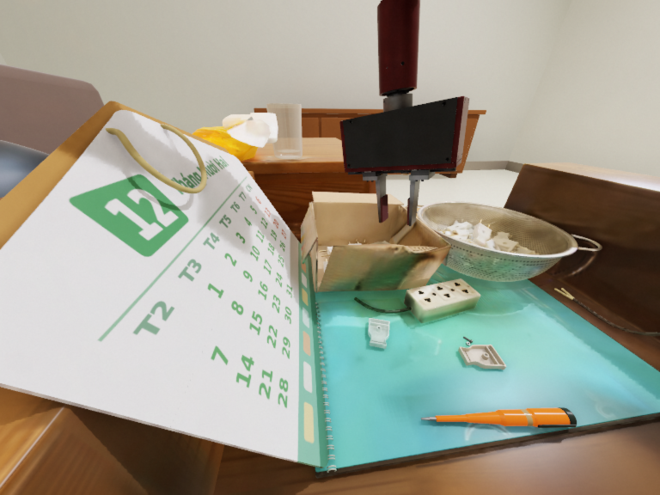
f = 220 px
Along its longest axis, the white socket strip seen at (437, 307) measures 10.5 cm.
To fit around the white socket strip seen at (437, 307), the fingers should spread 5.0 cm.
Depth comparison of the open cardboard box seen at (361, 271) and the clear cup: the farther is the clear cup.
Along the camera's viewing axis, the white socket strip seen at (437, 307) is 29.9 cm out.
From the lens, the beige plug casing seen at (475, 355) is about 26.4 cm away.
